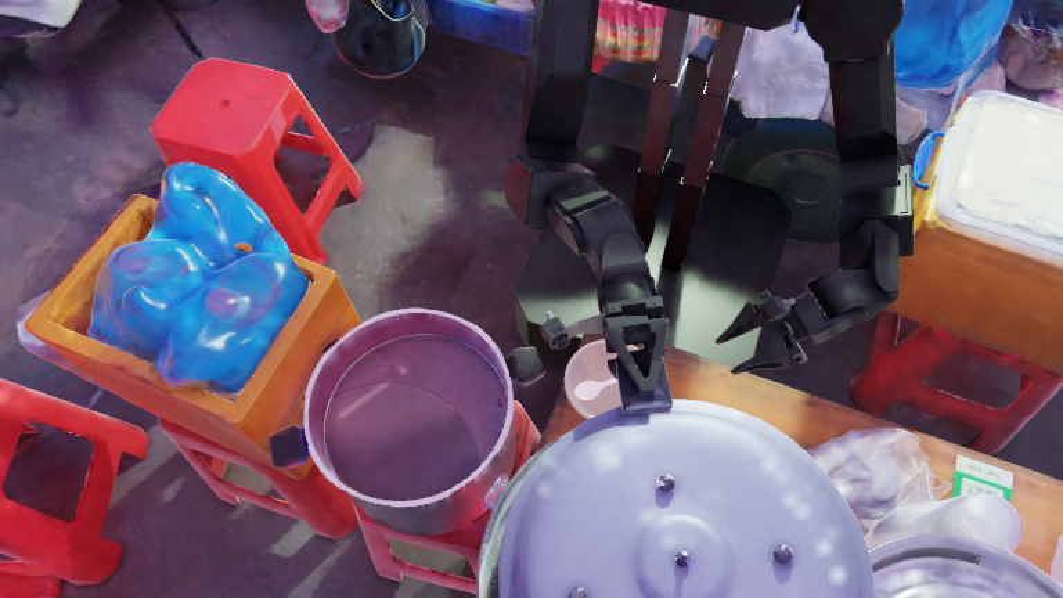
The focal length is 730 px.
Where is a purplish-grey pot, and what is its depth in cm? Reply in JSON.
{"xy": [395, 436], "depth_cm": 124.9}
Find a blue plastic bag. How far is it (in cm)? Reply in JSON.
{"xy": [194, 305], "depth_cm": 114.8}
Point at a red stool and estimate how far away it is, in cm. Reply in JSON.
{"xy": [230, 119], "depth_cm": 184.3}
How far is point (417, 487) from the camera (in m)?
1.206
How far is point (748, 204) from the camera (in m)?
1.949
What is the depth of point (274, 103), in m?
1.864
